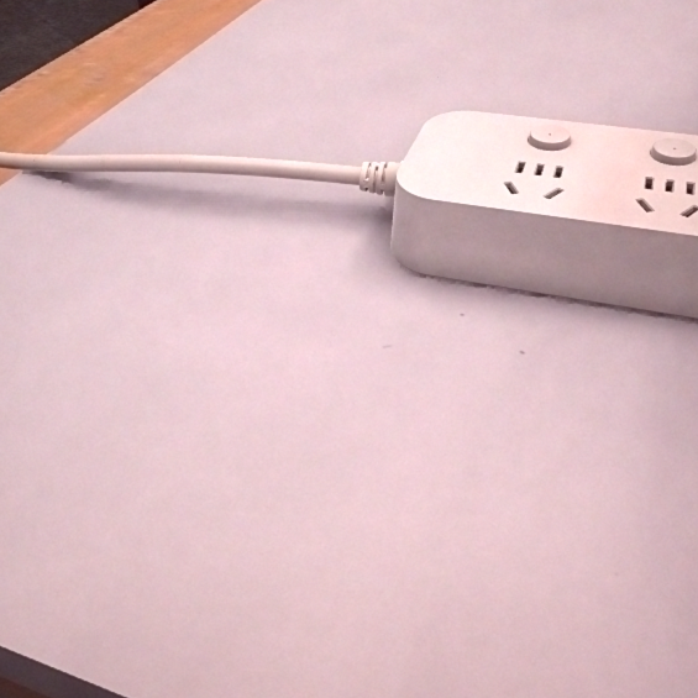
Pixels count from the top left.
> does the white power strip located at (601, 197) sit further than 10 cm away from the lens
(A) No
(B) Yes
B
> Camera-to-pixel (150, 646) range?
(A) 7 cm
(B) 11 cm
(C) 19 cm
(D) 33 cm
C
> distance the white power strip located at (601, 197) and pixel (609, 166)
(A) 1 cm
(B) 2 cm
B
